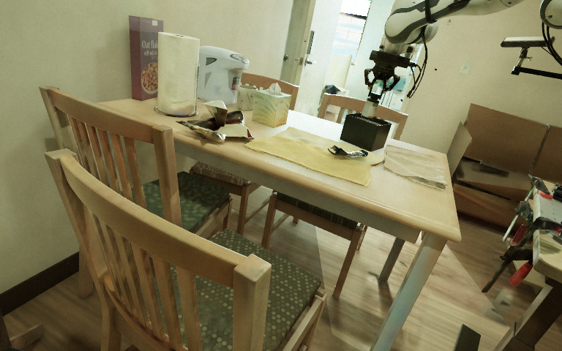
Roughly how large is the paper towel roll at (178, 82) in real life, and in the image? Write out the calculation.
Actual size ≈ 28.6 cm
Edges: (178, 34), (178, 114)
Size in the image = 114 - 34 = 80 px
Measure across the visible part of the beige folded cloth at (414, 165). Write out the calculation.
Actual size ≈ 22.2 cm
Edges: (384, 157), (444, 174)
Size in the image = √((444 - 384)² + (174 - 157)²) = 62 px
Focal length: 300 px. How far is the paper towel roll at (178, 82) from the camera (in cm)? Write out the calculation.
Depth = focal length × actual size / size in the image = 300 × 28.6 / 80 = 107.2 cm
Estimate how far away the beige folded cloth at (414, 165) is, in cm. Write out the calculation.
Depth = focal length × actual size / size in the image = 300 × 22.2 / 62 = 107.4 cm
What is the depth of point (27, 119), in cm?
100.3
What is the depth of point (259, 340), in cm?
46.5
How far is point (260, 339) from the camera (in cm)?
47.1
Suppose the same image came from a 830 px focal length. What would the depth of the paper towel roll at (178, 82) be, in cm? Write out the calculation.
Depth = focal length × actual size / size in the image = 830 × 28.6 / 80 = 296.7 cm
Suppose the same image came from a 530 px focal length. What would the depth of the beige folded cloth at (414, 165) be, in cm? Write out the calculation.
Depth = focal length × actual size / size in the image = 530 × 22.2 / 62 = 189.8 cm
